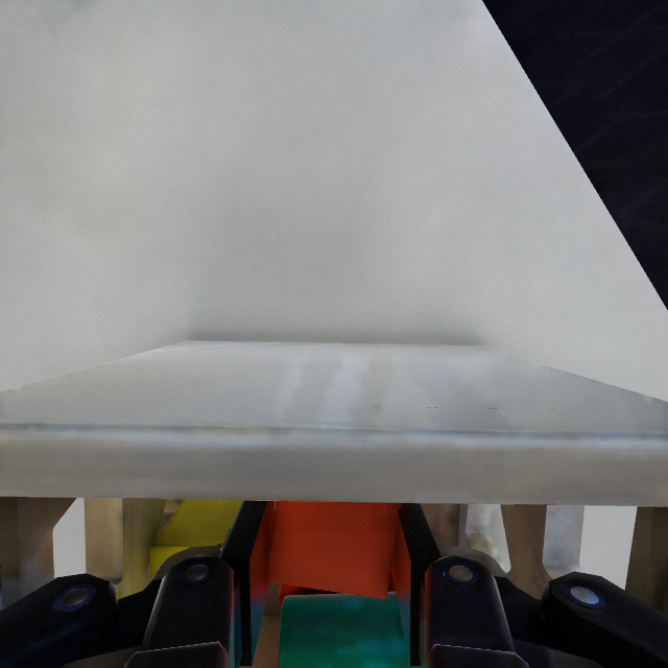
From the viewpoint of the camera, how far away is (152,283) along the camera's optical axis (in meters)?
0.207

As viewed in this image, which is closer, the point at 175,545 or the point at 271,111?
the point at 175,545

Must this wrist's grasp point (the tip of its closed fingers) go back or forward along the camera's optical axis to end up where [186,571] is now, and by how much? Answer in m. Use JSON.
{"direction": "back", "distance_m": 0.046}

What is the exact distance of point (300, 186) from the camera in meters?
0.204

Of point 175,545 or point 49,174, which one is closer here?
point 175,545

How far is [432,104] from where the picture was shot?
0.662 feet

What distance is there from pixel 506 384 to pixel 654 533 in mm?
40

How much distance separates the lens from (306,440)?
6.6 cm

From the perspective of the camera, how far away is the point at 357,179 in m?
0.204

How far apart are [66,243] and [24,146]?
0.152 feet

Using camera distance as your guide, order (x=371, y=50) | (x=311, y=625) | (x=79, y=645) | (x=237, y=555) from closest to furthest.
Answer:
(x=79, y=645), (x=237, y=555), (x=311, y=625), (x=371, y=50)

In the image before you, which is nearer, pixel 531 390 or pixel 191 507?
pixel 531 390

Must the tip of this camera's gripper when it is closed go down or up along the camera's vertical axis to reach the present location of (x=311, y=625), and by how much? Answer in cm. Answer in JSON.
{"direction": "down", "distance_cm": 3.5}

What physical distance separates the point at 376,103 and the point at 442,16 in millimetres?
47

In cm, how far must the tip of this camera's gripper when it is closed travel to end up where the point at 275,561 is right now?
2.2

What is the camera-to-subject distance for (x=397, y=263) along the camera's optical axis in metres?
0.207

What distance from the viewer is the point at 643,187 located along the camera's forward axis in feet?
3.096

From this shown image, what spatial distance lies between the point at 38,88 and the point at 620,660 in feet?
0.882

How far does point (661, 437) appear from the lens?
67mm

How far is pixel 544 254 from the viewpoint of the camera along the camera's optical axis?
207 millimetres

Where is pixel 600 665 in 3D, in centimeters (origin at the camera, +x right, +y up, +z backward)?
(3.9, -4.8, -6.6)

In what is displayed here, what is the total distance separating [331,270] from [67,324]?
0.409ft

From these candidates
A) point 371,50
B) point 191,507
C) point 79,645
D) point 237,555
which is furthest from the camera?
point 371,50

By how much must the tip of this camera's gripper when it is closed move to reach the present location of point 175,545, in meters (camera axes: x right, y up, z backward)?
(-0.051, -0.018, -0.023)

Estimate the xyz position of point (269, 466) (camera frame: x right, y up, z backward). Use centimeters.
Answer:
(-0.9, -1.9, -6.6)

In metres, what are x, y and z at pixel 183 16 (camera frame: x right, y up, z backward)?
(-0.067, 0.140, -0.198)

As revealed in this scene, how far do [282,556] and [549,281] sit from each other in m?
0.170
